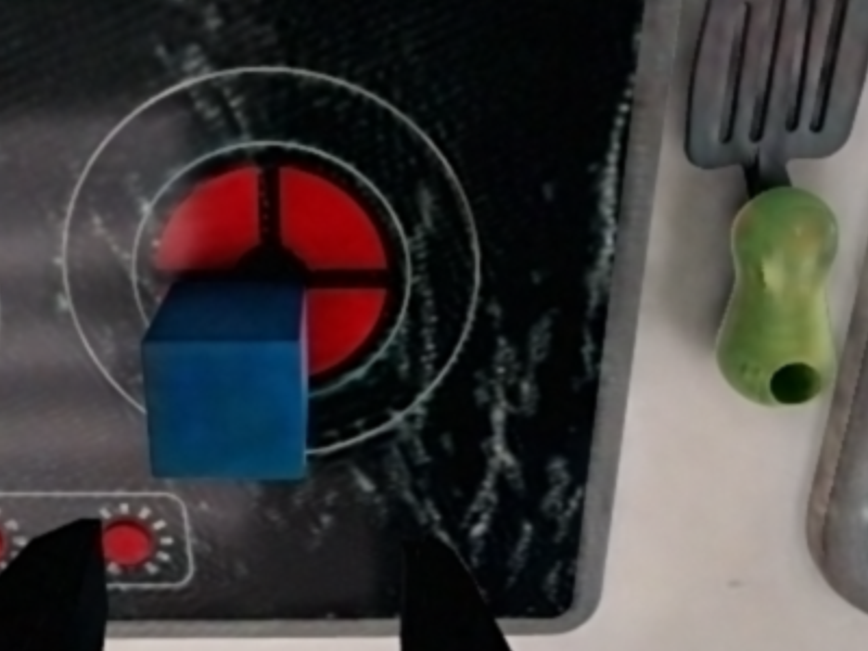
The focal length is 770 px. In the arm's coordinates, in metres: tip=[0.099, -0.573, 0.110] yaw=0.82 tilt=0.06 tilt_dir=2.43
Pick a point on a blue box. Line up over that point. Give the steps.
Blue box: at (220, 339)
Where the gripper would land: (273, 417)
Error right in the picture ≈ -0.007 m
Error up in the picture ≈ 0.034 m
Picture right, in the arm's axes = (cos(yaw), sin(yaw)) = (cos(0.82), sin(0.82)) = (0.682, 0.731)
Picture up, in the arm's axes = (-sin(yaw), cos(yaw)) = (-0.731, 0.682)
Move = error right · picture right + error up · picture up = -0.007 · (0.682, 0.731) + 0.034 · (-0.731, 0.682) = (-0.030, 0.018) m
New position = tip + move = (0.099, -0.573) + (-0.030, 0.018) = (0.069, -0.555) m
Distance to move = √((-0.030)² + 0.018²) = 0.035 m
Already lined up (within 0.02 m)? 0.035 ≥ 0.02, so no
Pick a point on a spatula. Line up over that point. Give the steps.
Spatula: at (780, 339)
Where the gripper would land: (273, 417)
Error right in the picture ≈ 0.104 m
Error up in the picture ≈ 0.028 m
Picture right, in the arm's axes = (cos(yaw), sin(yaw)) = (cos(0.82), sin(0.82)) = (0.682, 0.731)
Picture up, in the arm's axes = (-sin(yaw), cos(yaw)) = (-0.731, 0.682)
Move = error right · picture right + error up · picture up = 0.104 · (0.682, 0.731) + 0.028 · (-0.731, 0.682) = (0.050, 0.095) m
New position = tip + move = (0.099, -0.573) + (0.050, 0.095) = (0.149, -0.478) m
Distance to move = √(0.050² + 0.095²) = 0.107 m
Already lined up (within 0.02 m)? 0.107 ≥ 0.02, so no
